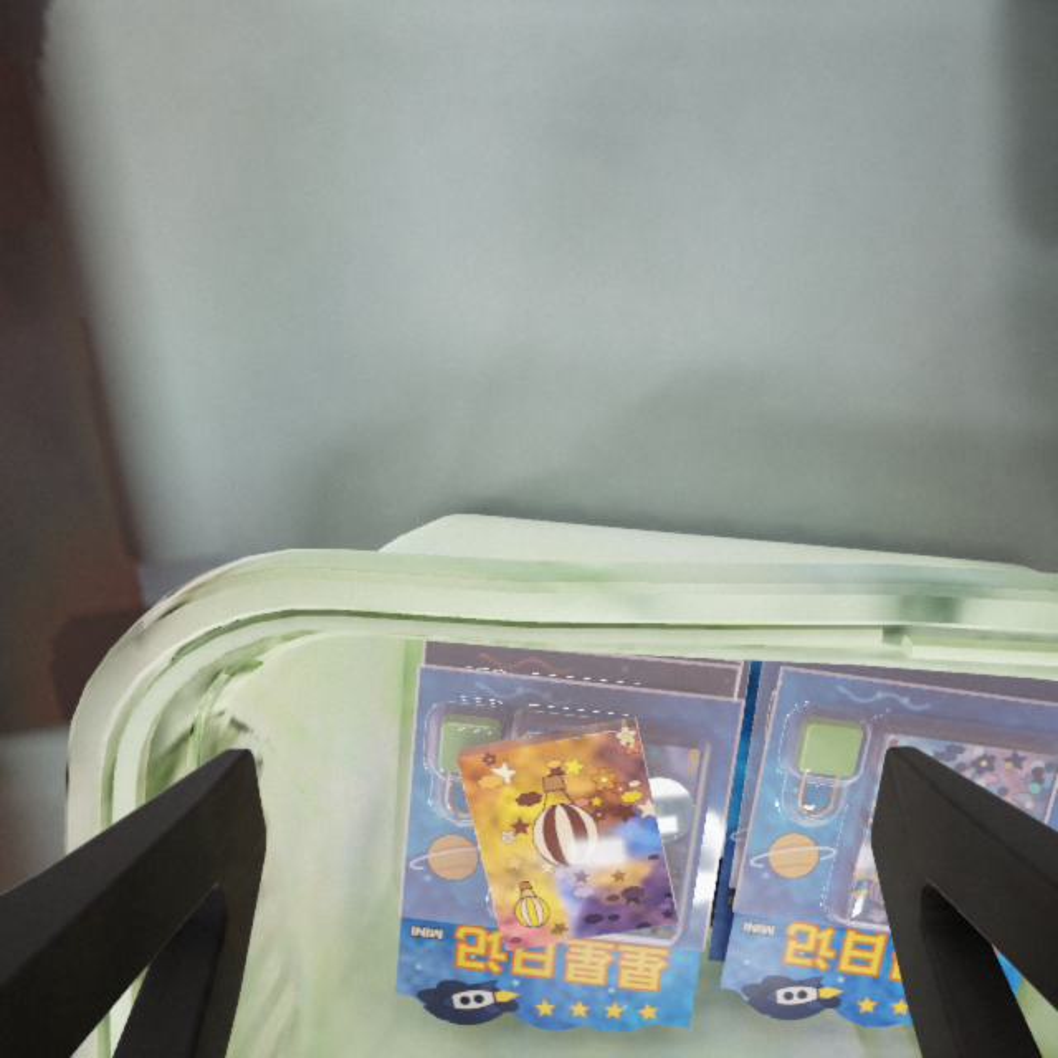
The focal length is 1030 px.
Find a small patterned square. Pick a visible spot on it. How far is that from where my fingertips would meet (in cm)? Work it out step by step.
Where the fingertips would meet: pixel (568, 791), depth ≈ 11.6 cm
Small patterned square: pixel (572, 855), depth ≈ 30.2 cm
Forward = object depth - fingertip depth = 30.2 - 11.6 = 18.6 cm
Right of the fingertips ≈ 0.8 cm
Down from the fingertips ≈ 6.6 cm
Distance = sqrt(forward^2 + right^2 + down^2) = sqrt(18.6^2 + 0.8^2 + 6.6^2) = 19.8 cm
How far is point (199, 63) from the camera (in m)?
0.342
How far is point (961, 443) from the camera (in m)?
0.362
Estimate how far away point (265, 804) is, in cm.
25.7
